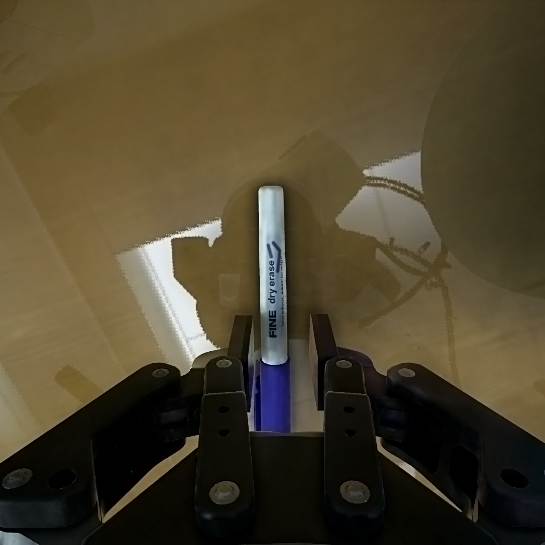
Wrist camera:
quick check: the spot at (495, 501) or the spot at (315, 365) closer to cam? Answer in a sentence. That would be the spot at (495, 501).
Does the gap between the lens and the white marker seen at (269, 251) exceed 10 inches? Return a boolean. False
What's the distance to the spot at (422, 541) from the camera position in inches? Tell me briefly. About 3.4 inches.
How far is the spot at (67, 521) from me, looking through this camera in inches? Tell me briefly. Somewhere near 3.8 inches.
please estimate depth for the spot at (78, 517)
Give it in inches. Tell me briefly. Approximately 3.8 inches.
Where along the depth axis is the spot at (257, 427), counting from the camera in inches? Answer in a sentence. That's 8.2 inches.
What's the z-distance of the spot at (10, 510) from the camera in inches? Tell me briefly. Roughly 3.7 inches from the viewpoint.
